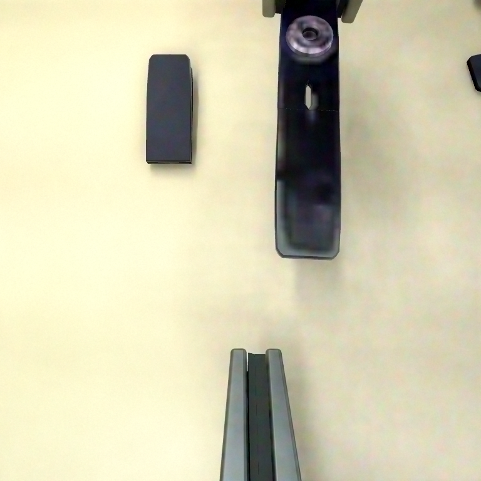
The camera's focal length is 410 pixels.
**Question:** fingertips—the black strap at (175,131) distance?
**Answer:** 109 mm

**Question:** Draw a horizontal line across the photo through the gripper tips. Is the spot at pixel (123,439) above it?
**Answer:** no

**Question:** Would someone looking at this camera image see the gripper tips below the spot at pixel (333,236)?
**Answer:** yes

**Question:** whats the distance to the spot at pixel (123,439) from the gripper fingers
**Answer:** 74 mm

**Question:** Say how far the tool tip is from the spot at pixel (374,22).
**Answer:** 174 mm

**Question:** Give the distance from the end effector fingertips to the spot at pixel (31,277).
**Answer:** 109 mm

